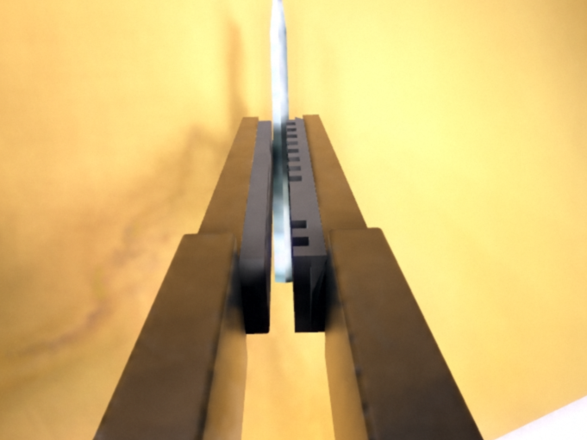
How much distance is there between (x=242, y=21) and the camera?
0.116m

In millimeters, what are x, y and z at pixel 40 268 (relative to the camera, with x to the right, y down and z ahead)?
(-71, 14, 118)

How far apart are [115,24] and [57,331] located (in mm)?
88

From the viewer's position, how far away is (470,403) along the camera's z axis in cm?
12.1

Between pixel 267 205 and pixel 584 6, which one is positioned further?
pixel 584 6

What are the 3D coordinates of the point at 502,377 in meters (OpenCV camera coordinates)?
(0.058, 0.044, 0.121)

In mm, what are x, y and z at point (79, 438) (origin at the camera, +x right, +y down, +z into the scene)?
(-61, 62, 120)

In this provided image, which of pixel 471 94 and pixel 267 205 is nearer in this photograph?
pixel 267 205

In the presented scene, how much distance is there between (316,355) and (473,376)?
44mm

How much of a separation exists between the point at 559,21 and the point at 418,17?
0.126ft

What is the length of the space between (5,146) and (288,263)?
8.7 centimetres

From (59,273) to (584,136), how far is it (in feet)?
0.494

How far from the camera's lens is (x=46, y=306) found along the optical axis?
0.388ft

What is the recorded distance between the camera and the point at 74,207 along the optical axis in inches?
4.62

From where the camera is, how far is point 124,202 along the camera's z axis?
0.386 ft

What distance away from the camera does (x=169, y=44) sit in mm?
116

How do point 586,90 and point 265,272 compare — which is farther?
point 586,90

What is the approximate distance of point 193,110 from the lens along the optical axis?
0.117 metres

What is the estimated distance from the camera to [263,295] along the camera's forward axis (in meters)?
0.050

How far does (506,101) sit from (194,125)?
8.6 centimetres

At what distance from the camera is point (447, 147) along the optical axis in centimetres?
11.8
